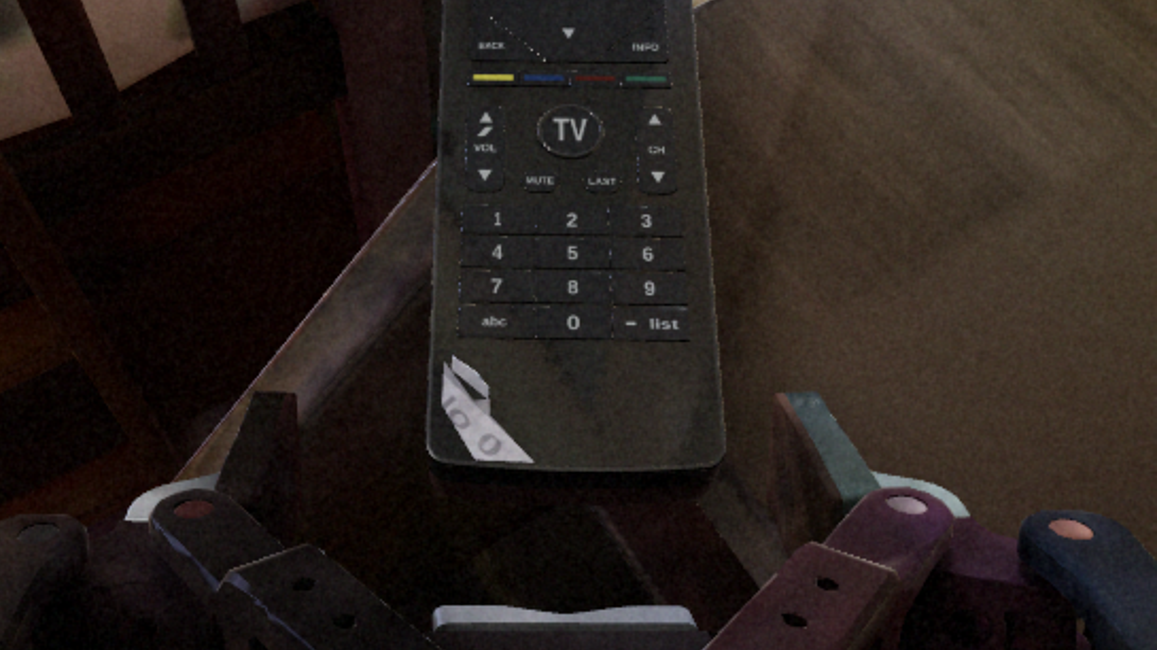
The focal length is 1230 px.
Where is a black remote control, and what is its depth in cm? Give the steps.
Pixel: (567, 147)
Edge pixels: (437, 166), (704, 166)
Apparent span = 704 − 437 = 267 px
Actual span ≈ 5.2 cm
Distance = focal length × actual span / apparent span = 1230 × 5.2 / 267 = 24.0 cm
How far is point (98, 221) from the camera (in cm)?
113.4
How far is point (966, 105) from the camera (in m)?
0.277
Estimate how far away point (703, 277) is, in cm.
22.7
